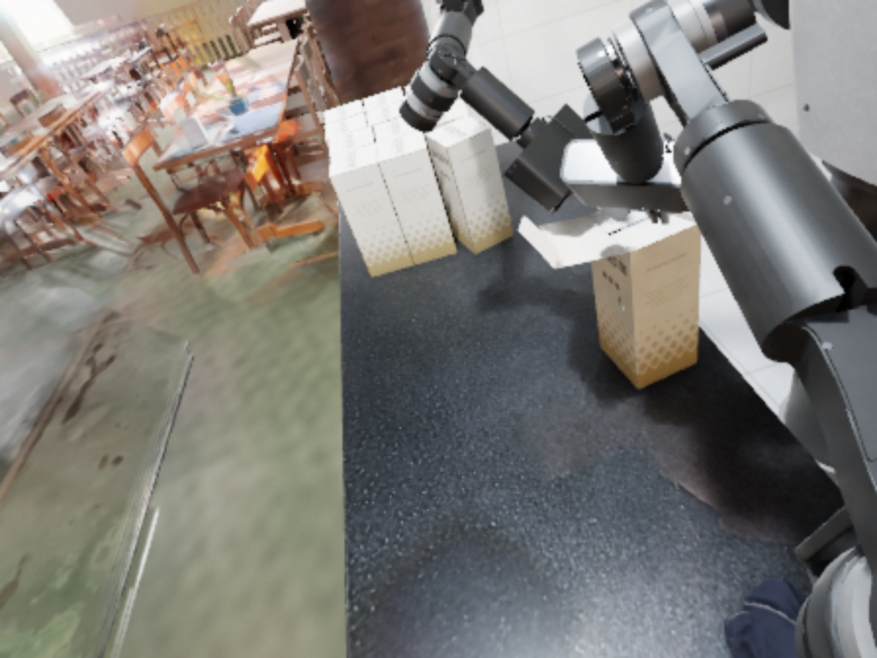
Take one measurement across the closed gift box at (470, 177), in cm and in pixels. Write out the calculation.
Real span: about 26.9 cm
Endpoints: (454, 121), (490, 246)
Span in the image = sqrt((490 - 454)^2 + (246 - 121)^2) = 130 px
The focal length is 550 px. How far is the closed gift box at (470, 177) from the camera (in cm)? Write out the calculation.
Depth = focal length * real span / span in the image = 550 * 26.9 / 130 = 113.8 cm
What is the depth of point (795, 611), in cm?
53.6
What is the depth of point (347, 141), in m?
1.179
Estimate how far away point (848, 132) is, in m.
0.531
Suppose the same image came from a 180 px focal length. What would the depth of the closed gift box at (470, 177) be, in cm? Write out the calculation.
Depth = focal length * real span / span in the image = 180 * 26.9 / 130 = 37.2 cm
